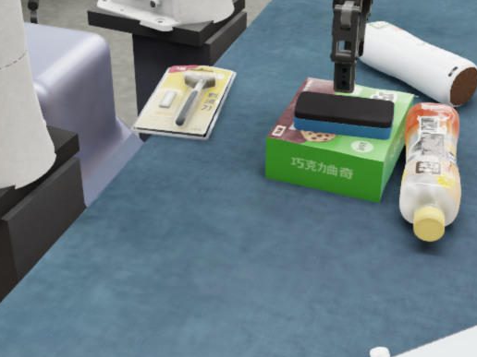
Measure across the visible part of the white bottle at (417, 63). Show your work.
Actual size ≈ 6.0 cm
Endpoints: (408, 83), (427, 43)
Size in pixels = √((427 − 408)² + (83 − 43)²) = 44 px
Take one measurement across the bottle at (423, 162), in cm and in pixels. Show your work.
Actual size ≈ 5.4 cm
Endpoints: (405, 161), (457, 165)
Size in pixels = √((457 − 405)² + (165 − 161)²) = 52 px
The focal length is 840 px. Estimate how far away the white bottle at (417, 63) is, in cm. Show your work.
Depth = focal length × actual size / size in pixels = 840 × 6.0 / 44 = 114.5 cm
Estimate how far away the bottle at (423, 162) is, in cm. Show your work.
Depth = focal length × actual size / size in pixels = 840 × 5.4 / 52 = 87.2 cm
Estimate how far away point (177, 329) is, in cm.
77.0
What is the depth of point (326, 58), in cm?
125.1
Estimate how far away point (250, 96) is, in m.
1.153
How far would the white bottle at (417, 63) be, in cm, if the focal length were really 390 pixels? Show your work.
Depth = focal length × actual size / size in pixels = 390 × 6.0 / 44 = 53.2 cm
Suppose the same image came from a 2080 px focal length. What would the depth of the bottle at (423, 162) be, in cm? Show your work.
Depth = focal length × actual size / size in pixels = 2080 × 5.4 / 52 = 216.0 cm
